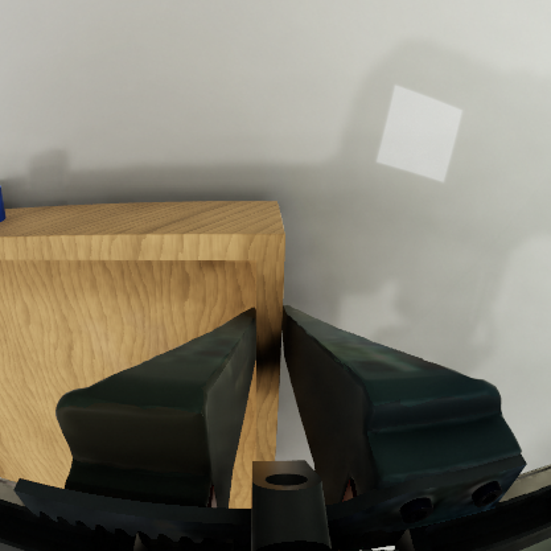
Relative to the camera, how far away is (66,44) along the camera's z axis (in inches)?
4.58

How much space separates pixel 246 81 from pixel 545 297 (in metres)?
0.197

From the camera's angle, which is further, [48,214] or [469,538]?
[48,214]

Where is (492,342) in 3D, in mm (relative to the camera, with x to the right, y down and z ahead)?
(124, 39, 191)

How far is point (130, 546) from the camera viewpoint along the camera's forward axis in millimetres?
54

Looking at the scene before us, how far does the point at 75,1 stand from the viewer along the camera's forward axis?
10.9cm

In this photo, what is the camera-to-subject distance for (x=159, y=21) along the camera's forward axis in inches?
4.63

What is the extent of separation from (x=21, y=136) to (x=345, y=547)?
182mm

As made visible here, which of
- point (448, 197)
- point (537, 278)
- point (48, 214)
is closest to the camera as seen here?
point (48, 214)

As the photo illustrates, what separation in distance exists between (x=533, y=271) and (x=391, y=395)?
16.9 centimetres

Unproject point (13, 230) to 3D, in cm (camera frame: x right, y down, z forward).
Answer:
(-8.8, -1.4, 10.6)

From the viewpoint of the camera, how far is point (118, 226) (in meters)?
0.109

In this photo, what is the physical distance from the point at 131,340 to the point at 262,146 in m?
0.101

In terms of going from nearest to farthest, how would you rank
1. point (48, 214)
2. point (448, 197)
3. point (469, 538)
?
1. point (469, 538)
2. point (48, 214)
3. point (448, 197)

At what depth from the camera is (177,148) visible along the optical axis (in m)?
0.139

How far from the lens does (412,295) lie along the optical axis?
0.173m

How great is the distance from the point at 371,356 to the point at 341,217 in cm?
9.0

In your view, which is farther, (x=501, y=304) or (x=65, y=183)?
(x=501, y=304)

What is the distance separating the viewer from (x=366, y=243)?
0.528 ft

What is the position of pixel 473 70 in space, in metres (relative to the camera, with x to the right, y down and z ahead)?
(0.087, -0.087, 0.132)

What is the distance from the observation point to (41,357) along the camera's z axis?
162 mm

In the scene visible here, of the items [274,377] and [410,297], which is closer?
[274,377]

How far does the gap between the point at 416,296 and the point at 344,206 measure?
2.32 inches
